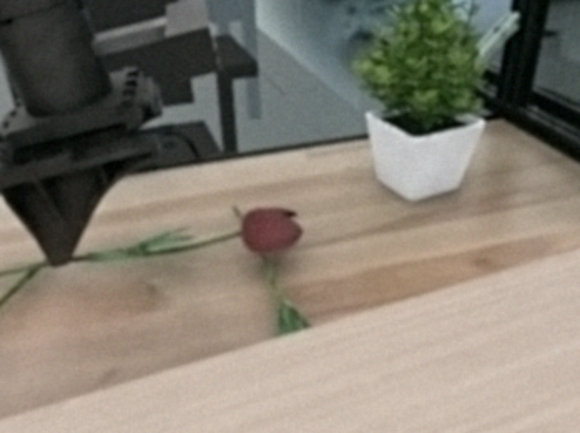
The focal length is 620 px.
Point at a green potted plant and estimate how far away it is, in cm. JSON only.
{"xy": [416, 130], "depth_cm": 52.5}
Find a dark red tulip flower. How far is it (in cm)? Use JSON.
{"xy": [271, 221], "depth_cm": 44.7}
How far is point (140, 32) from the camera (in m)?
0.364
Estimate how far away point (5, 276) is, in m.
0.472
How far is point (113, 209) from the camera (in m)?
0.554
